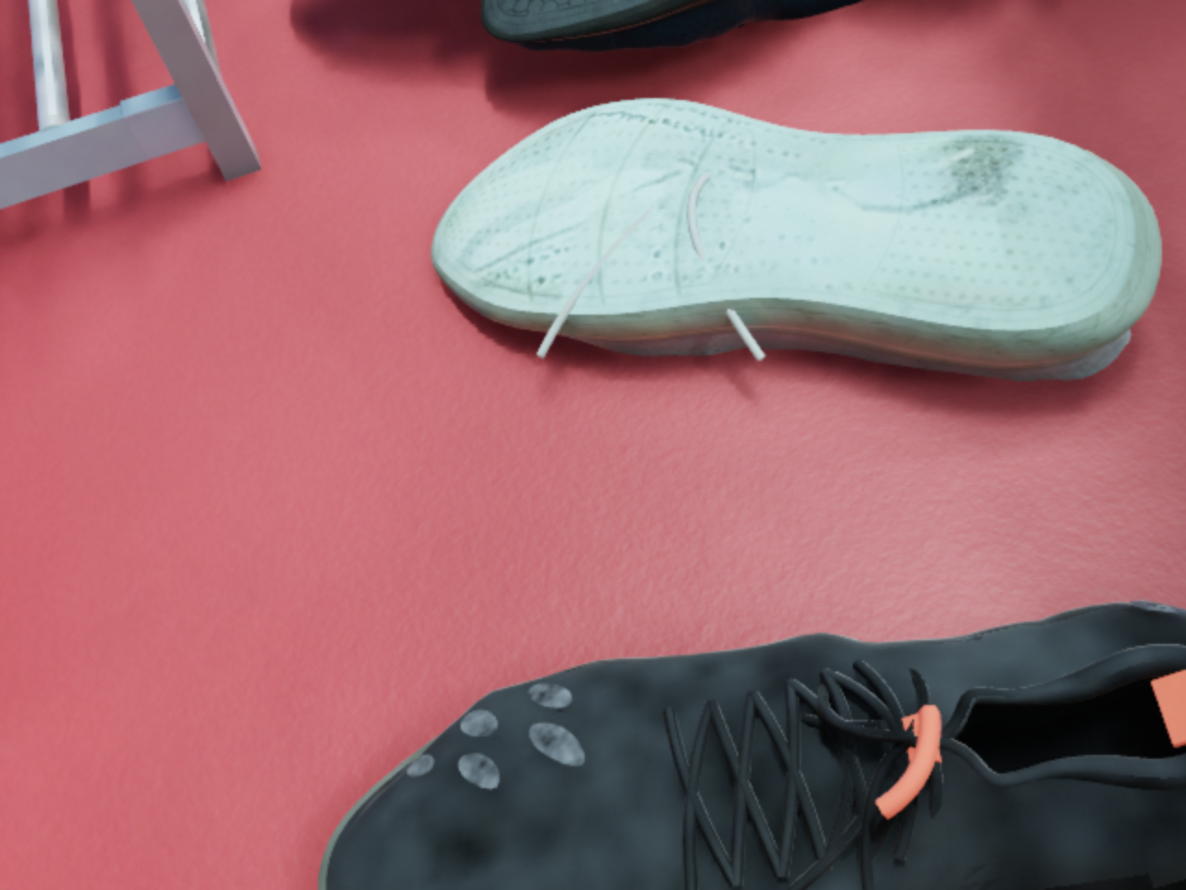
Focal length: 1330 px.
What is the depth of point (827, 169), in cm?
46.9
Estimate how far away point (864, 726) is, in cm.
32.5
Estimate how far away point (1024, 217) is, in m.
0.44
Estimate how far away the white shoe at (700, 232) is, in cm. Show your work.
Actual size ≈ 26.7 cm
Endpoints: (440, 220), (1161, 254)
Size in pixels = sqrt((1161 - 440)^2 + (254 - 220)^2) = 722 px
Depth = focal length * actual size / size in pixels = 1330 * 26.7 / 722 = 49.2 cm
